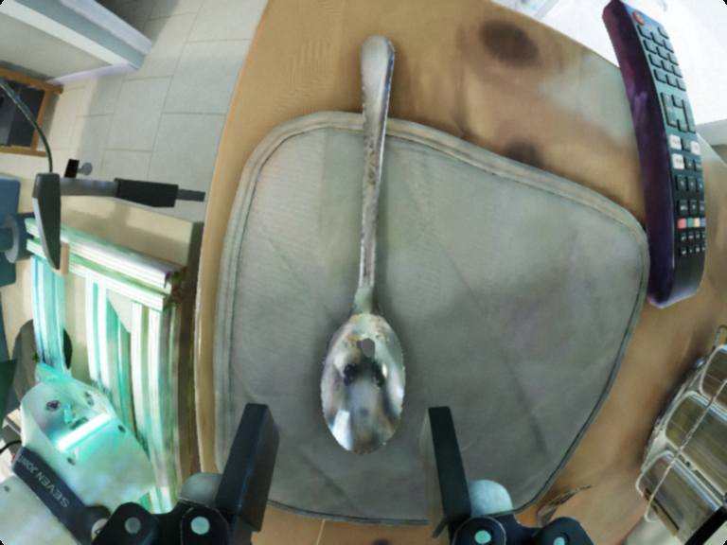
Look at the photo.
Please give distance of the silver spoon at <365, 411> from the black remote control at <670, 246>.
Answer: around 17.1 centimetres
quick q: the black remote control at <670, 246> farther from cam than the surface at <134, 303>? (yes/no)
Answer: no
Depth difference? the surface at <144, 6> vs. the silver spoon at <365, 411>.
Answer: around 69.3 centimetres
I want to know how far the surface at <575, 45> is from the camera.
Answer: around 10.8 centimetres
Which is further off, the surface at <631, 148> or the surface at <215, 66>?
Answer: the surface at <215, 66>
